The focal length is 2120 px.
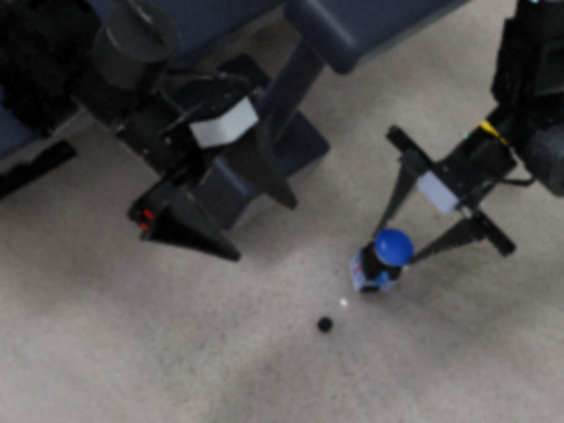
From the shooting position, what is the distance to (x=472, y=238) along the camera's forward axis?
6.762ft

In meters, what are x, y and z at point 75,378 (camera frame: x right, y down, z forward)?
(-0.192, 0.156, 1.977)

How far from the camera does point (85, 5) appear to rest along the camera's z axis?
6.095 ft

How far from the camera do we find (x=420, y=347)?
2.146 metres

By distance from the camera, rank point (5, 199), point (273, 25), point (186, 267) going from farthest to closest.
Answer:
1. point (273, 25)
2. point (186, 267)
3. point (5, 199)

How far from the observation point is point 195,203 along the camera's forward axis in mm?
2138

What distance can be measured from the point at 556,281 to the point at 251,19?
18.18 inches

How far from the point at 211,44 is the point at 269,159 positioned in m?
0.214

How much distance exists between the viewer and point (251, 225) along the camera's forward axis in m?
2.149

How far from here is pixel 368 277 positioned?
2115mm

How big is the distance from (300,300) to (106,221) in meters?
0.209

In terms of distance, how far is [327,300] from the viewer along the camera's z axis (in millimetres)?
2134

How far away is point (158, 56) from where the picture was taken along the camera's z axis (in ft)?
5.829

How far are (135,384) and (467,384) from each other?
14.06 inches

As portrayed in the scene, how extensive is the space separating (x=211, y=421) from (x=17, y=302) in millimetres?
215

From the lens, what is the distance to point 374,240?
2199mm

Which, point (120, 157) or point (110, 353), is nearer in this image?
point (110, 353)

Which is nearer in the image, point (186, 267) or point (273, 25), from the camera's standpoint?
point (186, 267)

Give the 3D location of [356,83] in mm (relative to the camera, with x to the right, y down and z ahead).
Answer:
(81, -139, 2306)

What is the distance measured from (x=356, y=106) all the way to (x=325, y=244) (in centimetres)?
19.2

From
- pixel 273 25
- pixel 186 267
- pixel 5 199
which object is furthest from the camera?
pixel 273 25

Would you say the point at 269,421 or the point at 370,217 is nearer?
the point at 269,421

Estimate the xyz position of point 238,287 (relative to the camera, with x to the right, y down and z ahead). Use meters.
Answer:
(-0.043, 0.076, 2.102)
